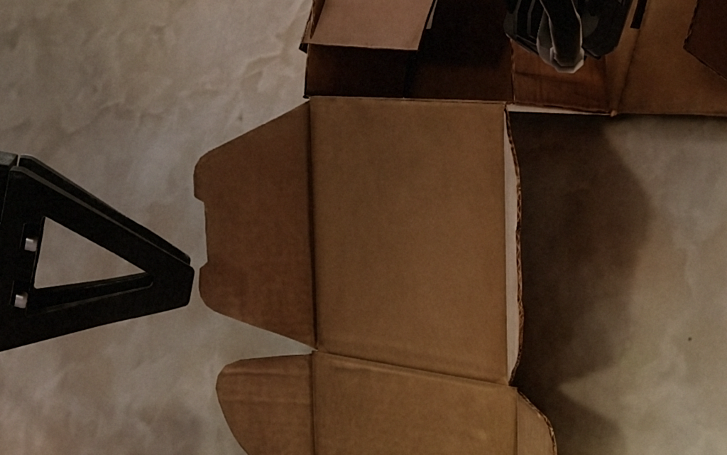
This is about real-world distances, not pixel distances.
Between pixel <703, 6> and pixel <493, 149>, the distance is nine centimetres.
From where the picture was taken, pixel <717, 453> is about sixty-one centimetres away.
Along the camera's viewing axis, pixel <703, 6> is fifty-eight centimetres out.
Straight-line distance, pixel <517, 156> to pixel <675, 407>: thirteen centimetres.
The actual distance between pixel <275, 370> and pixel <461, 266> is close to eleven centimetres.
The distance from the camera to pixel <275, 370> is seventy-one centimetres.
